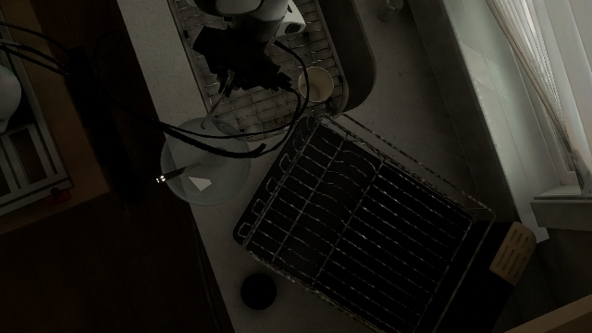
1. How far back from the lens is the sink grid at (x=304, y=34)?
Approx. 129.6 centimetres
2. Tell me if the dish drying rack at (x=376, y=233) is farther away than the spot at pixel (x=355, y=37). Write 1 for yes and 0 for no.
0
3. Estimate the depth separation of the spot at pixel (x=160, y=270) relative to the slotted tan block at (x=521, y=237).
Approx. 95.2 centimetres
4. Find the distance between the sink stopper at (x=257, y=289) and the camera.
Approx. 99.2 centimetres
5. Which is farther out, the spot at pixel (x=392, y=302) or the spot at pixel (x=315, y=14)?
The spot at pixel (x=315, y=14)
